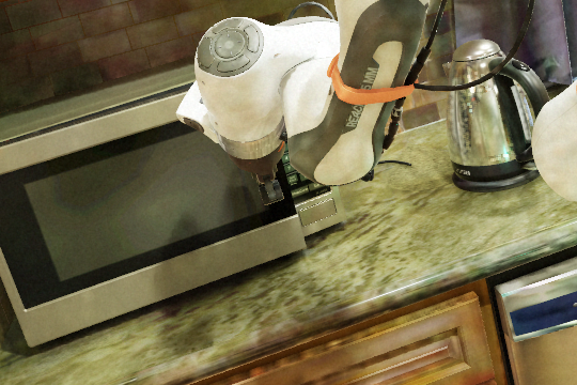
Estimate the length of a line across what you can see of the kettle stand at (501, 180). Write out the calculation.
Actual size ≈ 13.5 cm
Endpoints: (453, 182), (532, 180)
Apparent size = √((532 − 453)² + (182 − 180)²) = 79 px
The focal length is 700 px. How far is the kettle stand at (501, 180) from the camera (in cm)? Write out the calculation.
Distance from the camera = focal length × actual size ÷ apparent size = 700 × 13.5 ÷ 79 = 119.6 cm
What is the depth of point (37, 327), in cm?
99.5
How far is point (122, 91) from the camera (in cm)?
115.3
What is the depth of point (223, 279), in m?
1.096
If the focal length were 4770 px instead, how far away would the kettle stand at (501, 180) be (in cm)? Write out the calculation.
Distance from the camera = focal length × actual size ÷ apparent size = 4770 × 13.5 ÷ 79 = 815.1 cm
